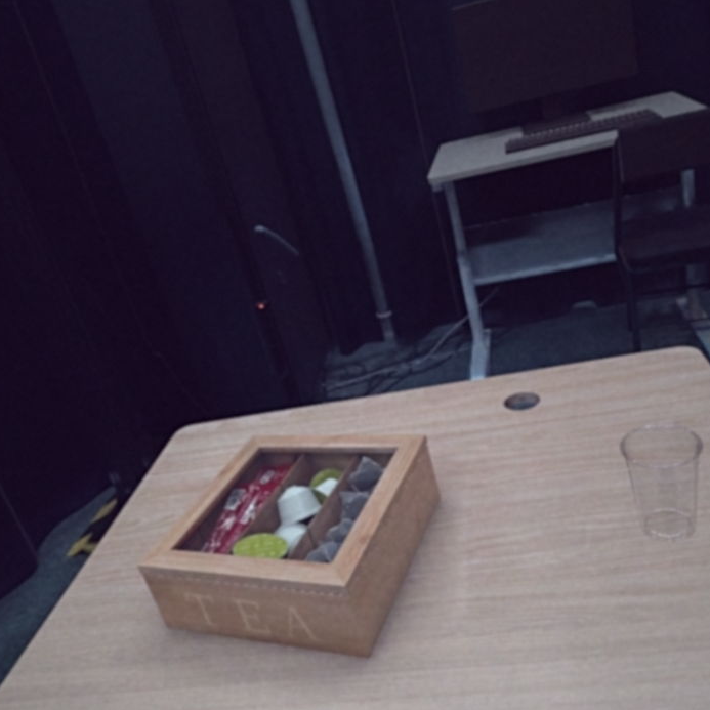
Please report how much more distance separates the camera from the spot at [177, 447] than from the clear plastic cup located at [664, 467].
Around 48.4 centimetres
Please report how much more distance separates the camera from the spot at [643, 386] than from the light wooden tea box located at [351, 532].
Around 25.9 centimetres
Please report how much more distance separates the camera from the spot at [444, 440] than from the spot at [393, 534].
Around 23.3 centimetres
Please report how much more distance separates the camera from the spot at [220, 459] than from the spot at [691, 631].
Around 45.9 centimetres
